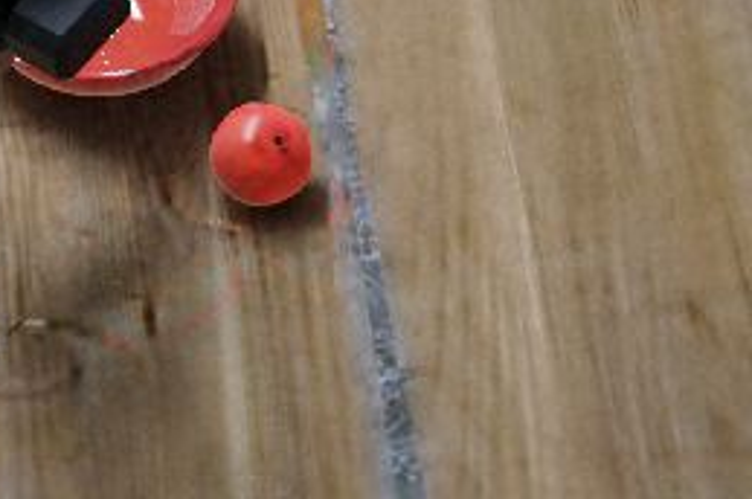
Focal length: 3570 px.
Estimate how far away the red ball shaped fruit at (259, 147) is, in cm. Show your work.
Physical span: about 5.7 cm
Edges: (259, 104), (259, 205)
Apparent span = 205 - 104 = 101 px
Depth = focal length * physical span / apparent span = 3570 * 5.7 / 101 = 201.5 cm
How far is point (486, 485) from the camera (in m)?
1.882
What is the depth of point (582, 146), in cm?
206.4
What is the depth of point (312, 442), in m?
1.907
